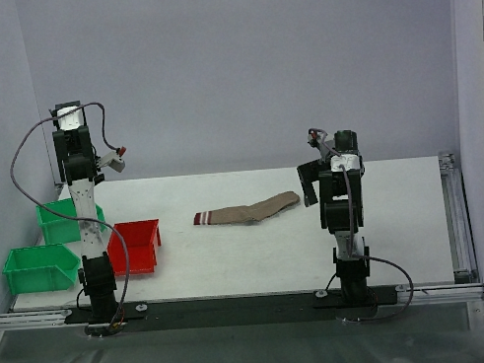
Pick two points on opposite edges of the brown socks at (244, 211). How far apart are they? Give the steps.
True span ≈ 26.9 cm
Endpoints: (202, 222), (296, 200)
Span in the image = √((296 - 202)² + (222 - 200)²) = 97 px
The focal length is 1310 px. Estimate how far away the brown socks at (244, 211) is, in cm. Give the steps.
Depth = focal length · true span / span in the image = 1310 · 26.9 / 97 = 363.3 cm
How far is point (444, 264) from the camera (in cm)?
322.3
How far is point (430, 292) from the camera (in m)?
3.130
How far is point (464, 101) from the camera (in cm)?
340.7
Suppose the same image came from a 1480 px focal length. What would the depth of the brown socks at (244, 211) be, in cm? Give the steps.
Depth = focal length · true span / span in the image = 1480 · 26.9 / 97 = 410.4 cm
